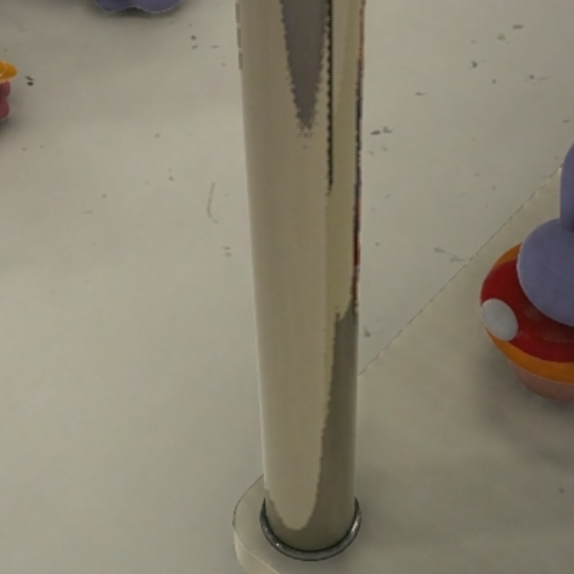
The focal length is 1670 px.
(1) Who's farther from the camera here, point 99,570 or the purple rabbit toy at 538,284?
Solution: point 99,570
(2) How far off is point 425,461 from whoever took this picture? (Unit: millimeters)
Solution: 496 millimetres
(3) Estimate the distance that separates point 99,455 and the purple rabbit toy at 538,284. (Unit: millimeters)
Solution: 179 millimetres
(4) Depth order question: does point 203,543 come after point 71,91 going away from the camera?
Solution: nope
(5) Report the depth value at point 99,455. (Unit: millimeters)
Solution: 574 millimetres
